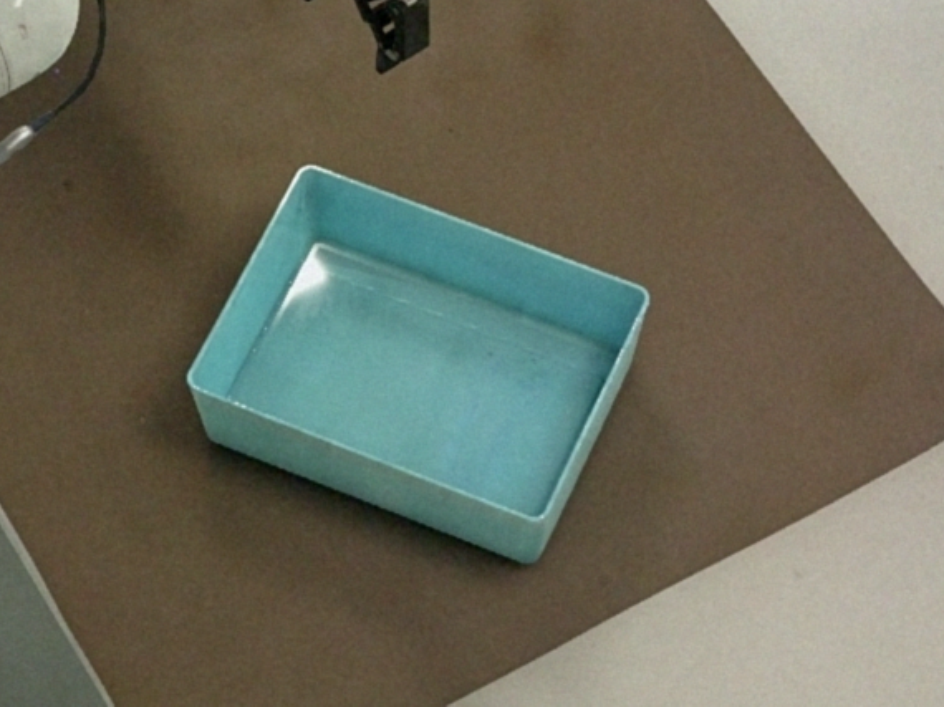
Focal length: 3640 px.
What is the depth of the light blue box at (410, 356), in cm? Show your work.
Real span ≈ 33.3 cm
Edge pixels: (235, 288), (599, 431)
Apparent span = sqrt((599 - 235)^2 + (431 - 288)^2) = 391 px
Distance = focal length * real span / apparent span = 3640 * 33.3 / 391 = 310.0 cm
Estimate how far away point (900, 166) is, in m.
3.21
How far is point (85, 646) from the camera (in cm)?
295.1
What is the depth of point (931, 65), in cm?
326.8
